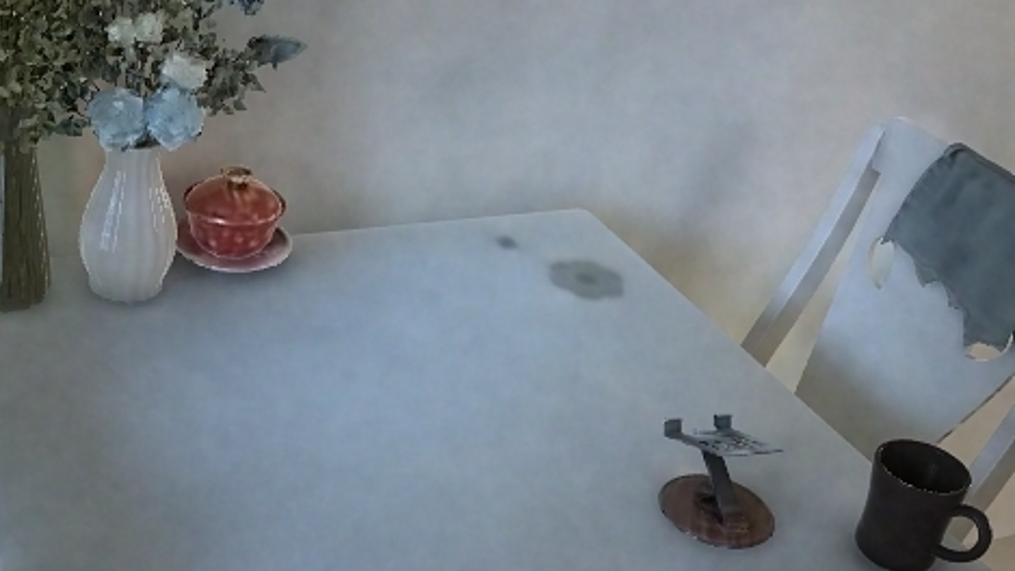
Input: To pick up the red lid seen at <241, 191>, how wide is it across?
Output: 0.3 feet
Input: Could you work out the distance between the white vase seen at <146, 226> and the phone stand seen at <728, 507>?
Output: 2.0 feet
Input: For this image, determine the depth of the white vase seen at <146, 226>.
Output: 5.0 feet
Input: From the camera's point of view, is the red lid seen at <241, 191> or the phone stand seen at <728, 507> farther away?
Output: the red lid
